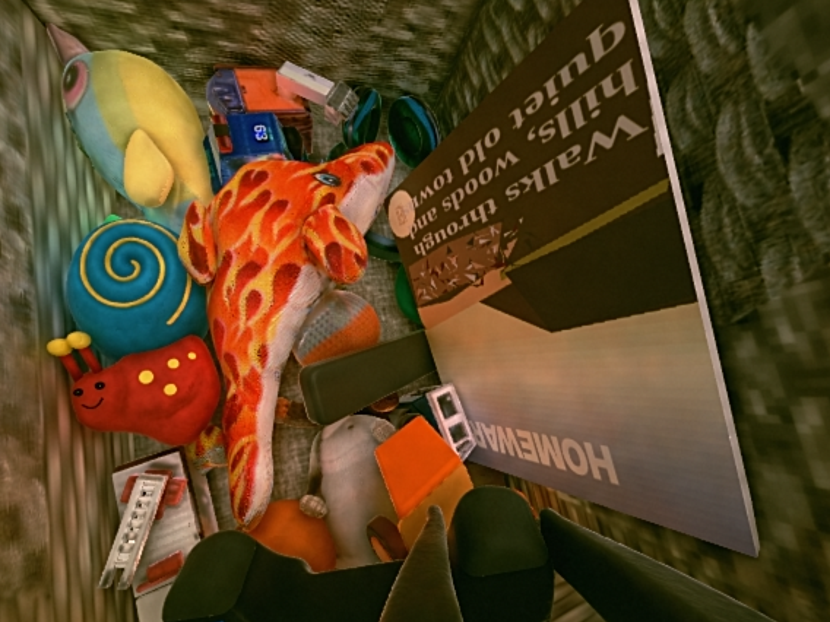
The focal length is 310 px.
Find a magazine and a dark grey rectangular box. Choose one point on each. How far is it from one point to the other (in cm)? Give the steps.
Magazine: pixel (599, 399), depth ≈ 18.5 cm
Dark grey rectangular box: pixel (351, 386), depth ≈ 23.2 cm
Gap in the image plane ≈ 15.6 cm
Depth gap = 23.2 - 18.5 = 4.7 cm
Total distance = √(gap in the image plane² + depth gap²) = √(15.6² + 4.7²) = 16.3 cm
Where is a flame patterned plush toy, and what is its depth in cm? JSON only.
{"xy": [249, 269], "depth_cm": 21.1}
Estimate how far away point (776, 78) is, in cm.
12.6
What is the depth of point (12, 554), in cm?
15.2
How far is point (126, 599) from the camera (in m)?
0.222
